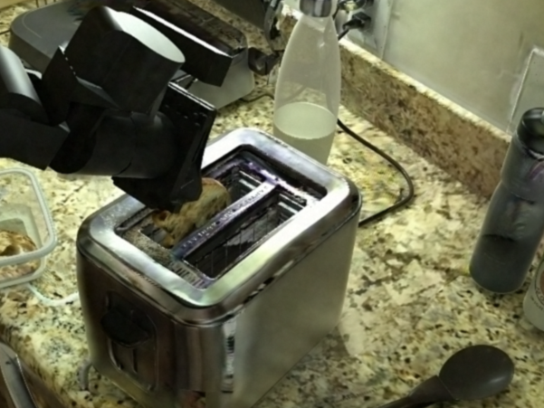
The depth of the bottle located at [308, 61] is 1.01 metres.
The estimated depth of the silver toaster located at [155, 319] from the camera is 0.72 metres.
From the lens, the point at [109, 285] is about 0.75 metres away.
The estimated distance from the silver toaster located at [155, 319] to the point at [490, 58] is 0.61 metres.
From the lens, the point at [520, 272] is about 0.98 metres away.
In camera coordinates, the point at [266, 109] has a depth of 1.28 metres.
From where the picture was taken, the point at [540, 84] is about 1.03 metres away.
The point at [247, 284] is at a depth of 0.72 metres.
